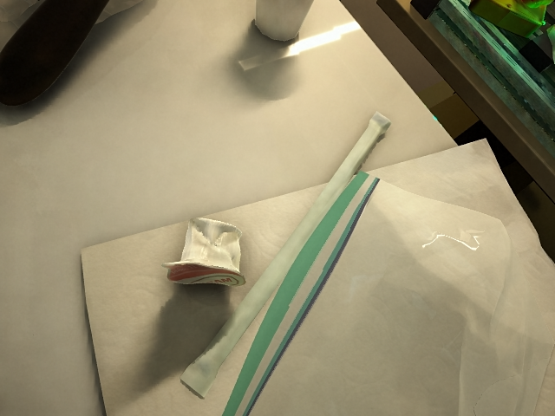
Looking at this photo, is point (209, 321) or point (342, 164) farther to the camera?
point (342, 164)

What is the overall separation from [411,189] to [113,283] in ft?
0.617

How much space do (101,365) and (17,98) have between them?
0.145 m

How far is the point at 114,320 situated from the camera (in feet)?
0.477

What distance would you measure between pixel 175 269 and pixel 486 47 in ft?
1.681

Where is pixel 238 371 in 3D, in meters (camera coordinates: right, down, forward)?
(-0.019, 0.078, 0.150)

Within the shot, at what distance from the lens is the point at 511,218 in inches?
8.69

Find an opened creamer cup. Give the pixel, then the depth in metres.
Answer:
(204, 254), 0.135 metres

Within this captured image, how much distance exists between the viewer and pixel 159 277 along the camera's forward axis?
157 millimetres

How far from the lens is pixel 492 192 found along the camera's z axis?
22.3cm

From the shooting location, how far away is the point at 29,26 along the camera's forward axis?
170 millimetres

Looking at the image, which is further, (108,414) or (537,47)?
(537,47)

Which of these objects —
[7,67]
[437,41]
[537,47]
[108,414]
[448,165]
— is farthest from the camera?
[437,41]

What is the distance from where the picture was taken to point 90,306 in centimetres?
14.5

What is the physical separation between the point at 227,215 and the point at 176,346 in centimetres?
7.1

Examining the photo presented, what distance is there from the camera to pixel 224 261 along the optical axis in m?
0.140

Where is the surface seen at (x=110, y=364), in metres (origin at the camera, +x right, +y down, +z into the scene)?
(-0.074, 0.069, 0.139)

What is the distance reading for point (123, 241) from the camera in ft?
0.526

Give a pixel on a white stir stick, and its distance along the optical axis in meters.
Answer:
[193, 376], 0.143 meters
